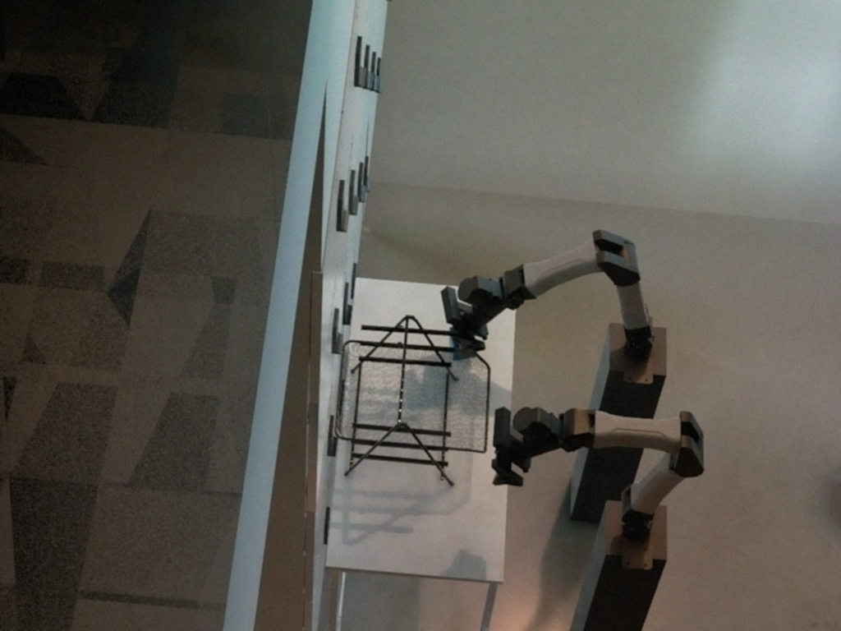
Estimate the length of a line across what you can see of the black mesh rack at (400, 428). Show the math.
True size ≈ 31.5 cm
Edges: (408, 463), (421, 326)
Size in pixels = sqrt((421 - 408)^2 + (463 - 326)^2) = 138 px
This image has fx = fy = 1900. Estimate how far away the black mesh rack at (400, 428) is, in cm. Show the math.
Depth = focal length * true size / size in pixels = 1900 * 31.5 / 138 = 433.7 cm
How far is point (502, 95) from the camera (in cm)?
608.6
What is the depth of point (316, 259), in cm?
333.4
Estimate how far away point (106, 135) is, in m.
2.858
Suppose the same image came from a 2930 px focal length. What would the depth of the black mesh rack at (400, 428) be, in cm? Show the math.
Depth = focal length * true size / size in pixels = 2930 * 31.5 / 138 = 668.8 cm
